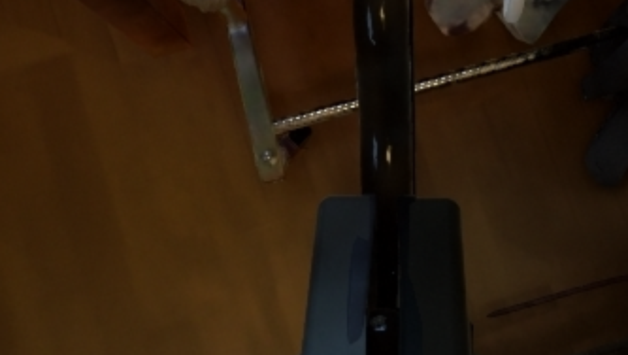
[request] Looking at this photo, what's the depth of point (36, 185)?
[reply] Point (36, 185) sits about 112 centimetres away.
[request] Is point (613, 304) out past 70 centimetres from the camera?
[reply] Yes.
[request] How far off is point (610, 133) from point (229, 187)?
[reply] Estimated: 46 centimetres.
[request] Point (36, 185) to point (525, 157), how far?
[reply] Around 58 centimetres.
